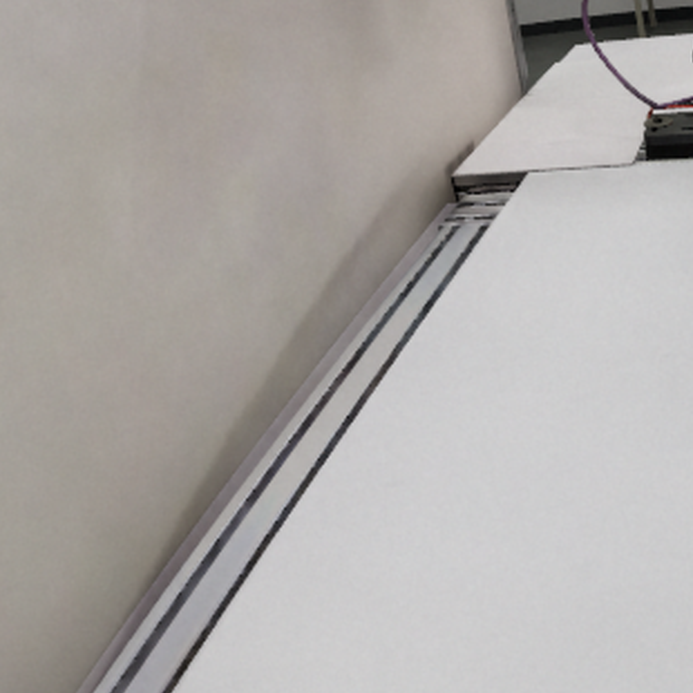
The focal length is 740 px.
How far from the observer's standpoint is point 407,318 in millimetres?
559

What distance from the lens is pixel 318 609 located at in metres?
0.34

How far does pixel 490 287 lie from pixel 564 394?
149 millimetres

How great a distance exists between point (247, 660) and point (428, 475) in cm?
13.8

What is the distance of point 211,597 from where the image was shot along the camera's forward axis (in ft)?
1.25

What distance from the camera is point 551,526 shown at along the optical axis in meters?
0.33

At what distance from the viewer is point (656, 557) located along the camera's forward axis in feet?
0.96

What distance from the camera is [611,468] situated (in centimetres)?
34.6

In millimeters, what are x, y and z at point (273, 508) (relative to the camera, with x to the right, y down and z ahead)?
(-45, 94, 426)

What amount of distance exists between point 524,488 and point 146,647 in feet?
0.72

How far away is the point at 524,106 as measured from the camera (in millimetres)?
895

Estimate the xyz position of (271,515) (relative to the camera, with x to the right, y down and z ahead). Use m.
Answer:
(-0.046, 0.097, 0.421)

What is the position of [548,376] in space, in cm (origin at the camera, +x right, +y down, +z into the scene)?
(11.9, 1.9, 42.4)

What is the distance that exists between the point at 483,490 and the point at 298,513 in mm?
102

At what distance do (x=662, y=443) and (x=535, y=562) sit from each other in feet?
0.31

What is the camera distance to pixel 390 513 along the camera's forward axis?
37.5 cm

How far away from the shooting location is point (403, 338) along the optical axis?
54.9 cm
